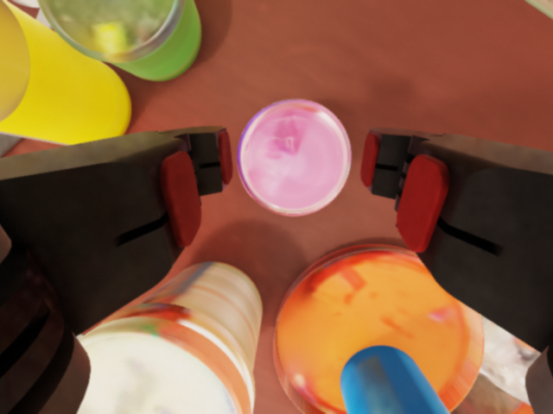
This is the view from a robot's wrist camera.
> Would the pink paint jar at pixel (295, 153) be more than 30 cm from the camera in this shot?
no
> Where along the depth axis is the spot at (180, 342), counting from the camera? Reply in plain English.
12.7 cm, roughly.
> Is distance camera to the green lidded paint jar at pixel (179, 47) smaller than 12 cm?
no
